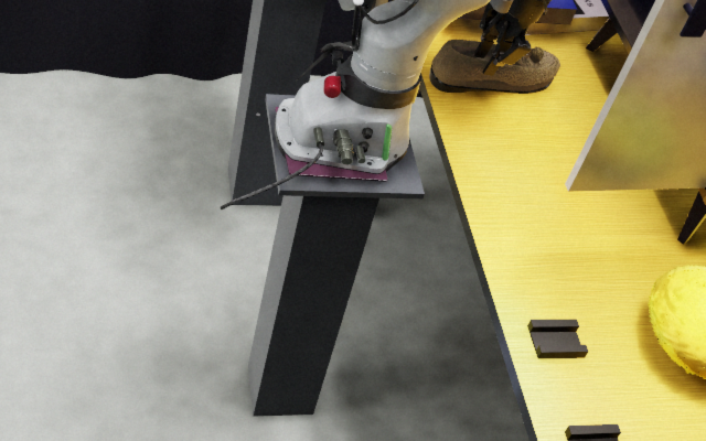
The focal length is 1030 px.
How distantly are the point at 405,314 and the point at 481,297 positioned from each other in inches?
8.38

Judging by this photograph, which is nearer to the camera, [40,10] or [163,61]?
[40,10]

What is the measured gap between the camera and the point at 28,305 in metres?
2.264

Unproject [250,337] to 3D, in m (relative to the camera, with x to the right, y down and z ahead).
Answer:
(-0.230, 0.265, 2.322)

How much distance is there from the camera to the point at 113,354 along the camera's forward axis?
2.222m

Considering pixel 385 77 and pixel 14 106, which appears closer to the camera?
pixel 385 77

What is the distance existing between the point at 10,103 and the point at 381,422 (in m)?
1.285

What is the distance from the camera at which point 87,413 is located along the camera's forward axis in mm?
2114

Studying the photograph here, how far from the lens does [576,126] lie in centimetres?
186.7

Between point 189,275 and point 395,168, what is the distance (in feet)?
2.870

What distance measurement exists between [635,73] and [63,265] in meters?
1.460

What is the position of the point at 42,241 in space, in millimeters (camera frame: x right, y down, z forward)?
(-720, 50, 2391)

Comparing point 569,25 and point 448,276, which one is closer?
point 569,25

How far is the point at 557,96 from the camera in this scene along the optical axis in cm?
191.6

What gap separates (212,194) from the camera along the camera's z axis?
8.519 ft

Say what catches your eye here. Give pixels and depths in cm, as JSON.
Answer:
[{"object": "dark grey holder", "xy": [568, 346], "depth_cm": 148.9}]

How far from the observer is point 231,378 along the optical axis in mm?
2239

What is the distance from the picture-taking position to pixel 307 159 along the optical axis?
1.642 m
